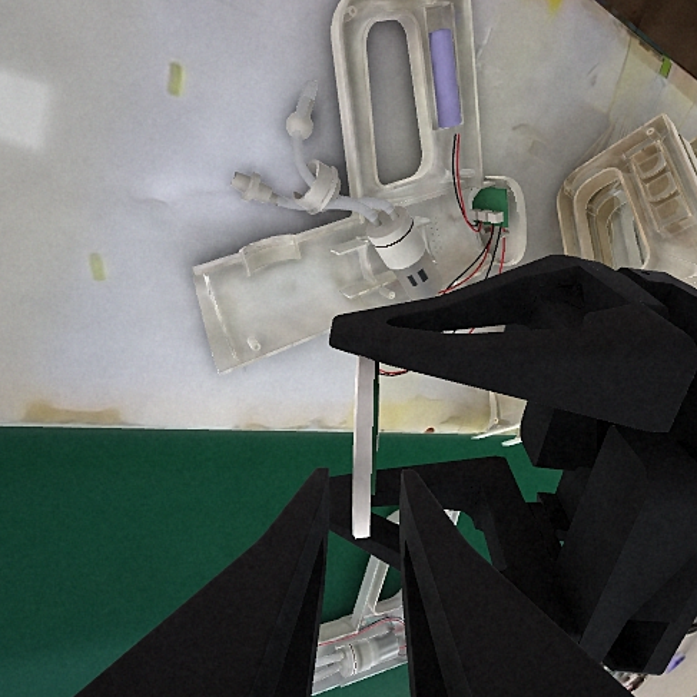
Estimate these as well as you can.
Range to the white plastic housing at pixel (x=440, y=171)?
Answer:
approximately 290 mm
What is the depth value of the point at (x=574, y=629)?
Answer:
approximately 127 mm
From the camera's point of view, which is nearer: the point at (x=471, y=666) or the point at (x=289, y=165)?
Answer:
the point at (x=471, y=666)
If I drew a straight line from the white plastic housing at pixel (x=440, y=171) to the purple battery at pixel (x=444, y=49), how long would it be?
Answer:
approximately 69 mm
What's the camera's distance to the purple battery at pixel (x=444, y=49)?
Answer:
approximately 247 mm
